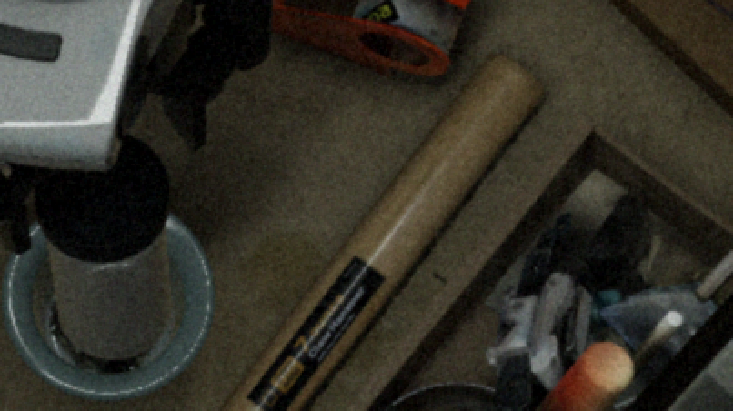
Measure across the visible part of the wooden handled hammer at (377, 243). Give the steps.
Real size: about 2.8 cm
Edge pixels: (356, 227), (410, 268)
Size in pixels = sqrt((410 - 356)^2 + (268 - 227)^2) = 68 px
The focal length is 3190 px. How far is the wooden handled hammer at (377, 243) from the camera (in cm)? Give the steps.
Distance = focal length * real size / size in pixels = 3190 * 2.8 / 68 = 131.4 cm
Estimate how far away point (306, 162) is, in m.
1.32
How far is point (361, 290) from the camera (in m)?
1.29
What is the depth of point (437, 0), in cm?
128.7
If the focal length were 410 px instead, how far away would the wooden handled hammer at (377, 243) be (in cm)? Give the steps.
Distance = focal length * real size / size in pixels = 410 * 2.8 / 68 = 16.9 cm
